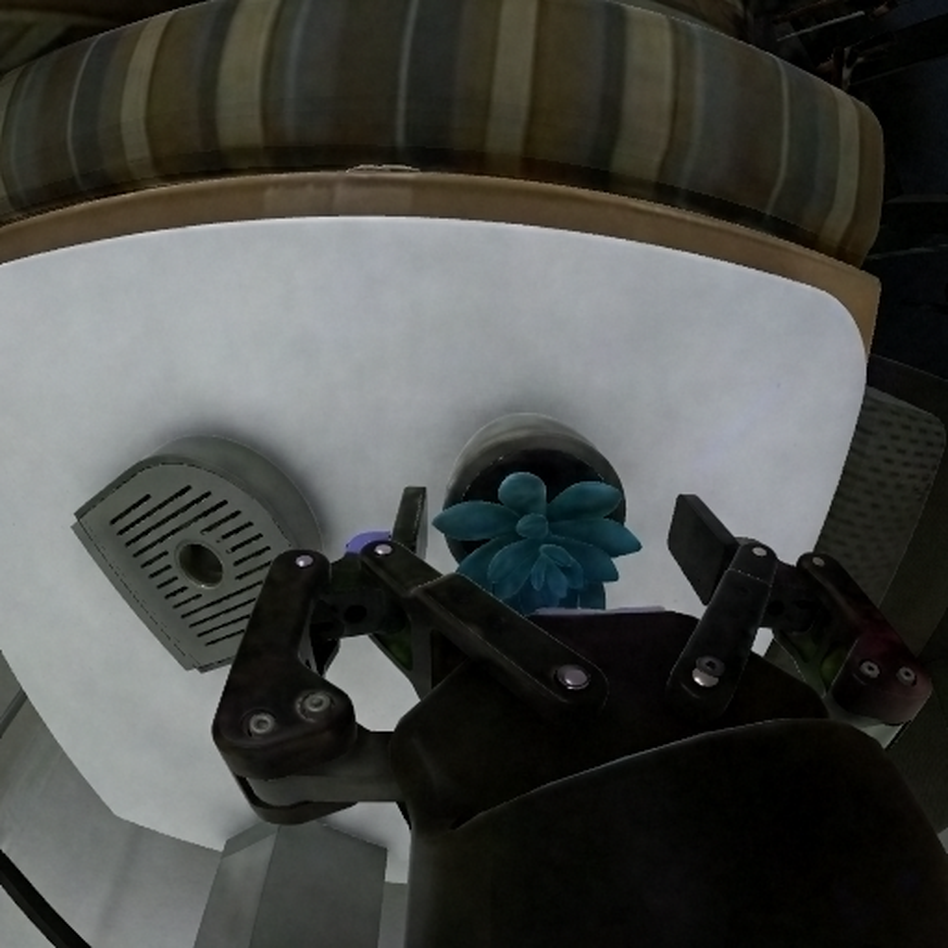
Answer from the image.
Operator: Is the tool tip left of the spot at pixel (815, 397)?
Robot: Yes
Operator: Say how far the tool tip is from the spot at pixel (237, 89).
Robot: 249 millimetres away.
Operator: Ignoring left-right and up-down, how far ahead of the fingers along the gripper's axis is the spot at pixel (469, 130)?
Robot: Something like 93 millimetres.
Operator: sideways move needed to align with the spot at pixel (469, 130)?
Robot: 28 millimetres left, more or less.
